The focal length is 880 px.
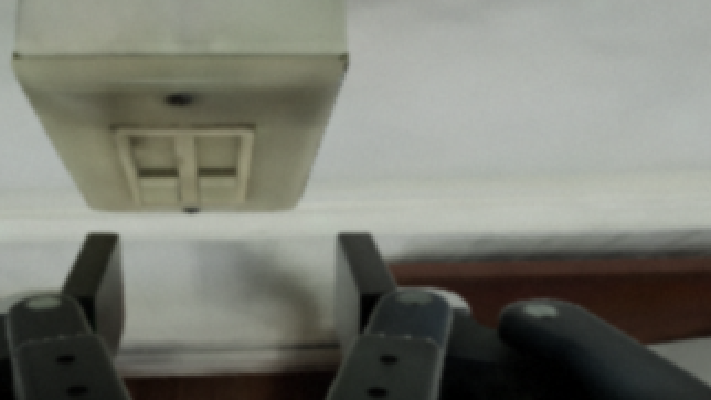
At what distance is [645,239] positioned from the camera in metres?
0.598

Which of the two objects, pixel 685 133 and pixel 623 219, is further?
pixel 623 219

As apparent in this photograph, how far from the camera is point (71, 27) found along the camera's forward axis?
0.576 feet

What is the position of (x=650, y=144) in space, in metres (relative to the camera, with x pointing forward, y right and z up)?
(0.416, 0.131, 0.025)

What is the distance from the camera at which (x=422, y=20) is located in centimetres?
27.4

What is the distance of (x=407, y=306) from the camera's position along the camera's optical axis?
141 mm

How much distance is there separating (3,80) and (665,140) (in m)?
0.285

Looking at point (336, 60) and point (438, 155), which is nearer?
point (336, 60)

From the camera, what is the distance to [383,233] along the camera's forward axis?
45.2cm

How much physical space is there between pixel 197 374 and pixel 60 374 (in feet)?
4.044

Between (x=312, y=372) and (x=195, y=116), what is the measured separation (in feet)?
3.845

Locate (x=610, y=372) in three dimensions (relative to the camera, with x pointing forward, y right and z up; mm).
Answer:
(123, 33, -23)

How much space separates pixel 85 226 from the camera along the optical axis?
423 millimetres

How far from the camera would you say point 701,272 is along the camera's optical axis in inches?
25.16

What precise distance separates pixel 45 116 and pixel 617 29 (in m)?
0.186

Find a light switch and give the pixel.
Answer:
(157, 65)

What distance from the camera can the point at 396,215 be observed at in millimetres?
448
